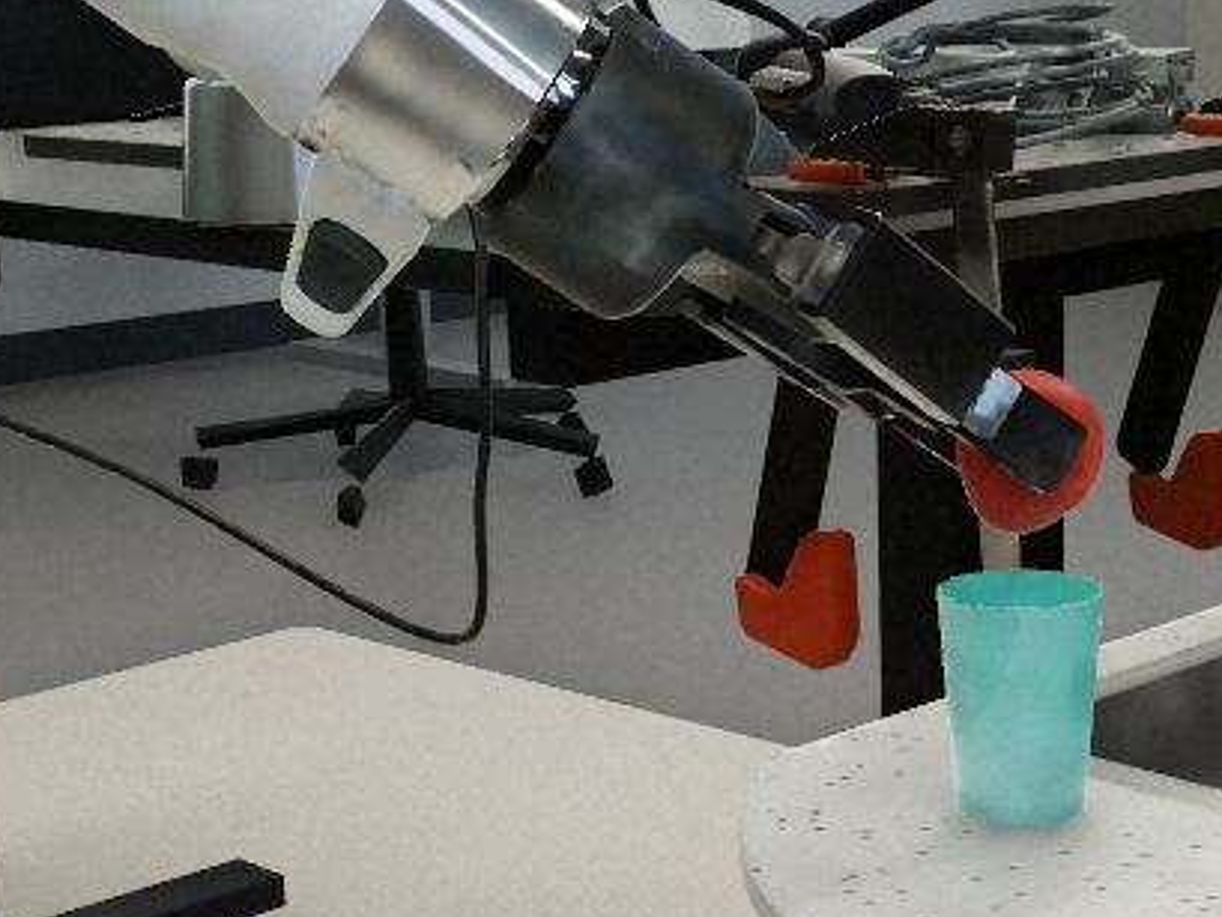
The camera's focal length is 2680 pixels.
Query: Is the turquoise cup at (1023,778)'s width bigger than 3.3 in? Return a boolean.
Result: False
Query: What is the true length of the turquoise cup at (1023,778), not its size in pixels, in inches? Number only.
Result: 3.1
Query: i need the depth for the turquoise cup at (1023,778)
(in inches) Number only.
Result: 30.1
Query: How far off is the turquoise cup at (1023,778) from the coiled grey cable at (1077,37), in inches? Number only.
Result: 24.5
